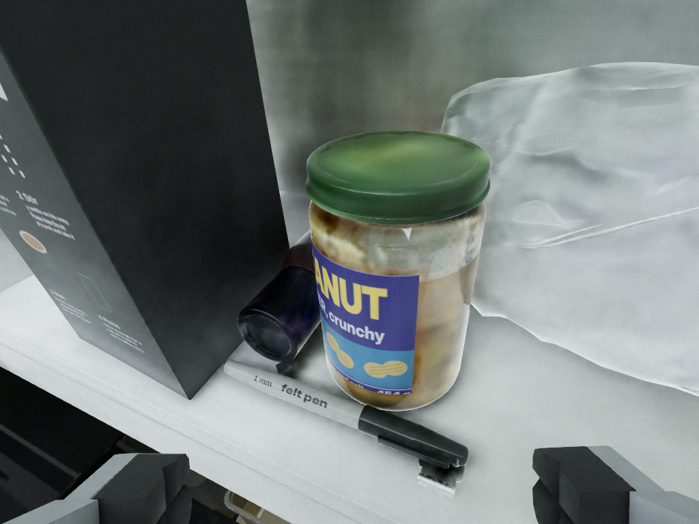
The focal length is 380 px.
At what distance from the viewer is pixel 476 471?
0.18 metres

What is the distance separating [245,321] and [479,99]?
0.595ft

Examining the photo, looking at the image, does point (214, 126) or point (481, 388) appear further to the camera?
point (481, 388)

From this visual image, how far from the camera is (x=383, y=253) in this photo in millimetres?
143

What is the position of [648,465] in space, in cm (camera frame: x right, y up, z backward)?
(13.6, -9.2, -17.4)

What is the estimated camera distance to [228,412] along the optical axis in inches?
8.17

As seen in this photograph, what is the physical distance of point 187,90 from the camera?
0.17 metres

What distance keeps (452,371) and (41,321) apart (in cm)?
28.8

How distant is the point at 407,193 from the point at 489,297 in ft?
0.37

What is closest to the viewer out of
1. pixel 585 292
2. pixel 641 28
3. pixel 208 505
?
pixel 585 292

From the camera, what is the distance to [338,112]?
368 mm

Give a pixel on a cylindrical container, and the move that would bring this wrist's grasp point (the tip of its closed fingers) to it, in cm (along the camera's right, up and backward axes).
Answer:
[287,310], offset (-3.6, 2.1, -12.4)

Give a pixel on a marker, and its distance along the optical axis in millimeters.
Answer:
[305, 391], 201 millimeters

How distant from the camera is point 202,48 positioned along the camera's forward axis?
172 millimetres

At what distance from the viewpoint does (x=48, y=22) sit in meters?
0.12

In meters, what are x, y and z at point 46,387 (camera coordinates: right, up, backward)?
(-0.238, -0.099, -0.301)

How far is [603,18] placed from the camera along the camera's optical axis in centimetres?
25.3

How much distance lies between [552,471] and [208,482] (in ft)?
1.96

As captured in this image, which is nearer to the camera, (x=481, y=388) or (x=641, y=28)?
(x=481, y=388)
